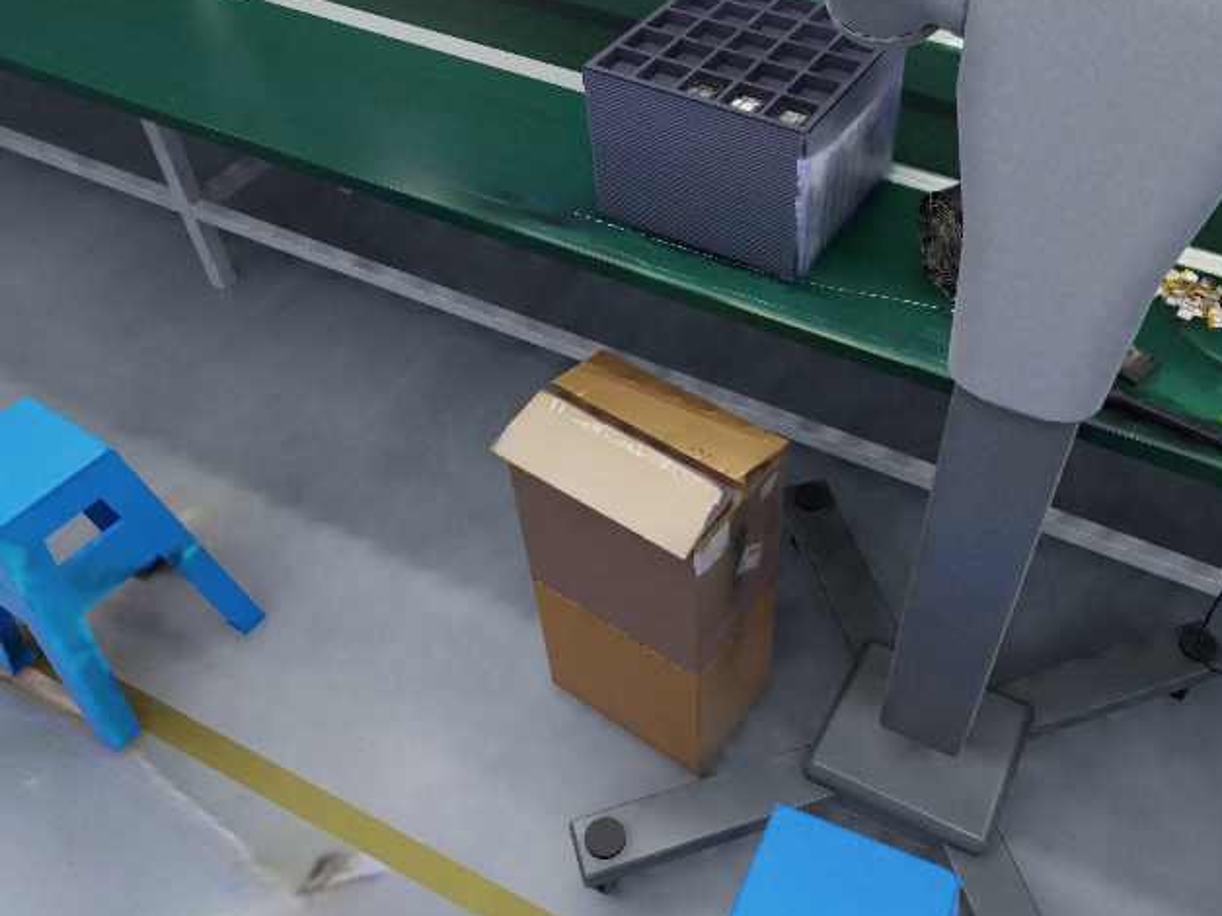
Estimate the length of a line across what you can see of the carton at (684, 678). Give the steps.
True size ≈ 35.5 cm
Opposite edges: (551, 677), (769, 679)
Apparent size = √((769 - 551)² + (679 - 677)²) = 218 px
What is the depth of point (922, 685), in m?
1.40
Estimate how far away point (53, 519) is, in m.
1.48
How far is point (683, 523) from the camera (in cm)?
126.3
